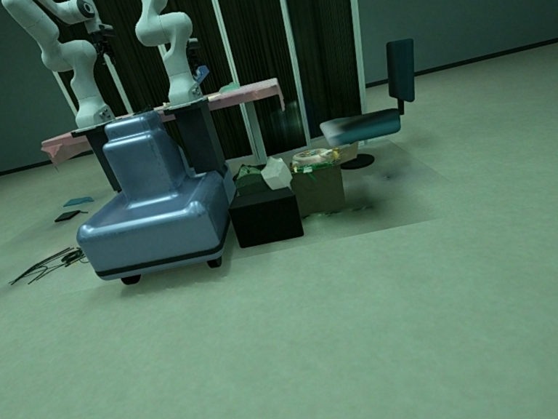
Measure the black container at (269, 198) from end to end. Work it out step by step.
Physical size ≈ 43.7 cm
Edges: (254, 165), (270, 242)
Apparent size = sqrt((270 - 254)^2 + (242 - 165)^2) = 79 px
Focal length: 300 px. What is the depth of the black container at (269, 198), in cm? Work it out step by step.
Distance = focal length * physical size / apparent size = 300 * 43.7 / 79 = 165.9 cm
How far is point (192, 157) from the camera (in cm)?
159.2
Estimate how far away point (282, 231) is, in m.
1.56
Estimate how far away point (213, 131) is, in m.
1.62
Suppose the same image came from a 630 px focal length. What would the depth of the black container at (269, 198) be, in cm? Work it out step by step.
Distance = focal length * physical size / apparent size = 630 * 43.7 / 79 = 348.5 cm
